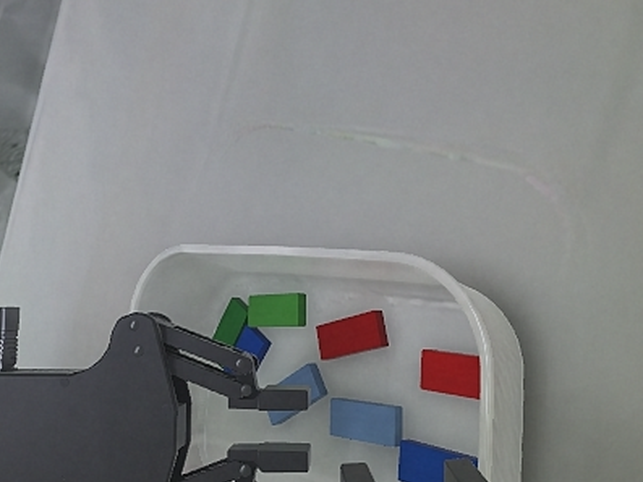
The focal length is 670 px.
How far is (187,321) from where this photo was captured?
0.442m

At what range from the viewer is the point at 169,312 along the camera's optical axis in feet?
1.421

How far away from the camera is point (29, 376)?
0.862 ft

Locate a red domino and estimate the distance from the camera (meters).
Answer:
(465, 377), 0.325 meters

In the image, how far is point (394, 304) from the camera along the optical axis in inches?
14.32

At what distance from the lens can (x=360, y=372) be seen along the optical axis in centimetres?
37.4

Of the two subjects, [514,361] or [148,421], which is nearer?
[148,421]

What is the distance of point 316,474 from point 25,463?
17.5 centimetres

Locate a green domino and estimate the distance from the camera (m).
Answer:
(268, 311), 0.413 m

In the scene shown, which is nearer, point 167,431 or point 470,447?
point 167,431

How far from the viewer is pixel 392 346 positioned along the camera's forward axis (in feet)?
1.188

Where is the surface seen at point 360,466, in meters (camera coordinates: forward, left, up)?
(0.187, -0.010, -0.062)

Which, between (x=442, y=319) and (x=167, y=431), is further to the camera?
(x=442, y=319)

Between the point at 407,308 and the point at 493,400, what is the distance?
100 mm

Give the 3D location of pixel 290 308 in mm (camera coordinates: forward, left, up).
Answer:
(401, 19, -40)

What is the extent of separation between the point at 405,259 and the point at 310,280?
11.5 cm

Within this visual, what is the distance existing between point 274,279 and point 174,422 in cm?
16.7

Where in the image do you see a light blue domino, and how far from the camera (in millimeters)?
[342, 411], 369 millimeters

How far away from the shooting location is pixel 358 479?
0.588ft

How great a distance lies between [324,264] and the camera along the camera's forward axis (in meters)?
0.341
